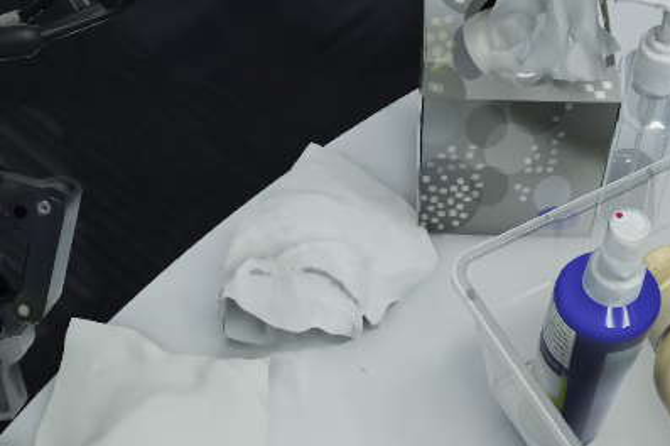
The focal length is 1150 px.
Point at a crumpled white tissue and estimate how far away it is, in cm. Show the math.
Position in the image: (368, 259)
Edges: (248, 342), (387, 189)
Apparent size = √((387 - 248)² + (342 - 189)²) = 207 px
Physical size ≈ 13.7 cm
Distance from the camera = focal length × physical size / apparent size = 1150 × 13.7 / 207 = 76.1 cm
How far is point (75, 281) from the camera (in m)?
1.590
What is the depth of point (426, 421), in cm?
66.2
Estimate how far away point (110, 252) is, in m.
1.623
